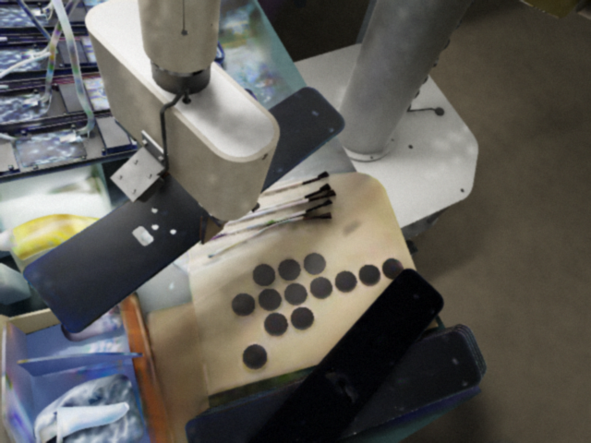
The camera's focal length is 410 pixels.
- closer to camera (the black cover seen at [61, 283] vs the thin sticks seen at [327, 195]): black cover
- range offset pixel [461, 424] behind pixel [243, 363] (inches): 28.2
- estimated depth of pixel [201, 25] (inches): 8.3
- pixel [500, 177] z distance from camera (inches): 63.4
- pixel [40, 380] observed depth (inches): 18.9
- distance camera to pixel [295, 141] (inches): 18.7
